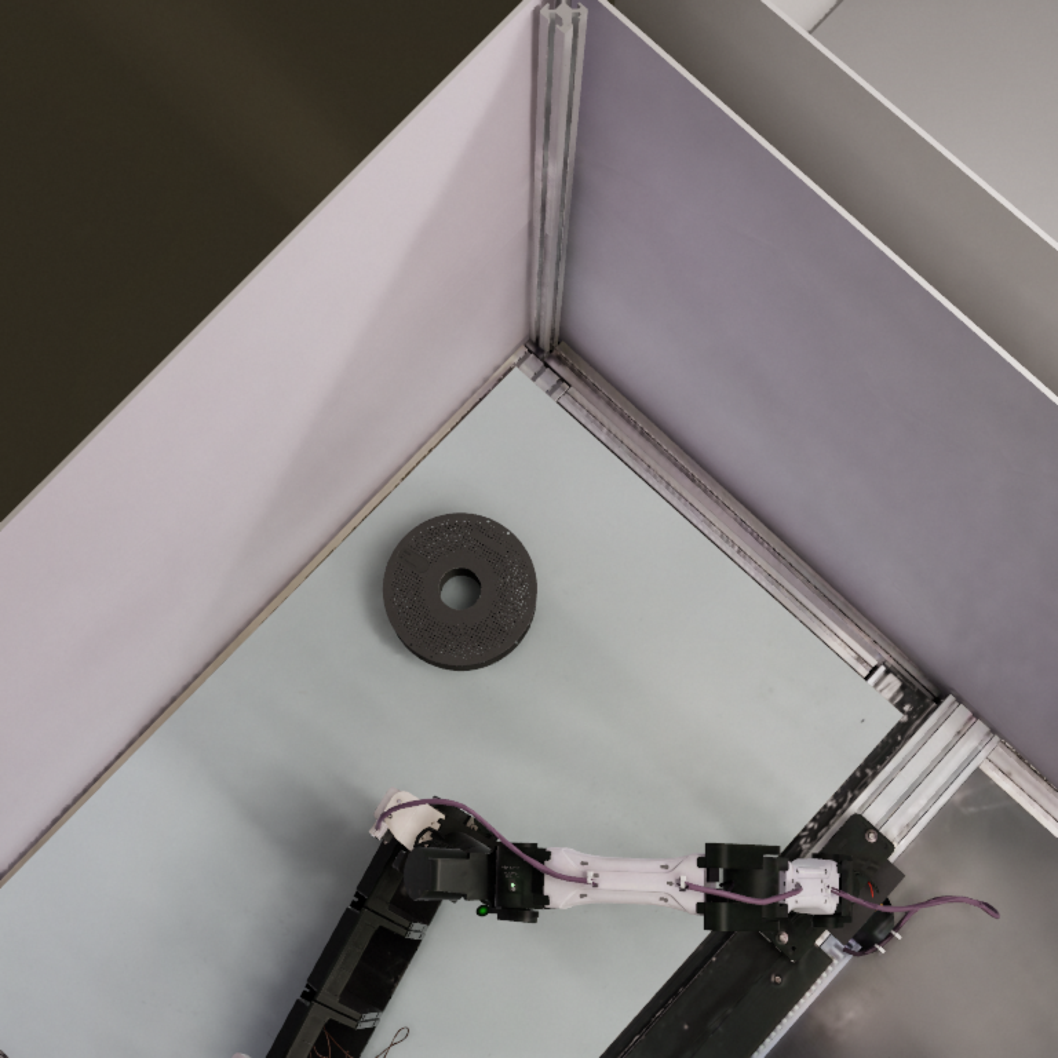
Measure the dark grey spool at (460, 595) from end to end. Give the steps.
Real span ~ 21.2 cm
Opposite edges: (460, 512), (460, 670)
Span in pixels = 670 - 512 = 158 px
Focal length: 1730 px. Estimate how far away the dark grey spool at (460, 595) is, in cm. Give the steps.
Distance from the camera = focal length * real span / span in pixels = 1730 * 21.2 / 158 = 232.1 cm
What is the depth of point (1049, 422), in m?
1.433
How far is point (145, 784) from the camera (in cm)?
226.4
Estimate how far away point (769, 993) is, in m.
2.217
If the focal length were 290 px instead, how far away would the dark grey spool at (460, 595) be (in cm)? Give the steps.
Distance from the camera = focal length * real span / span in pixels = 290 * 21.2 / 158 = 38.9 cm
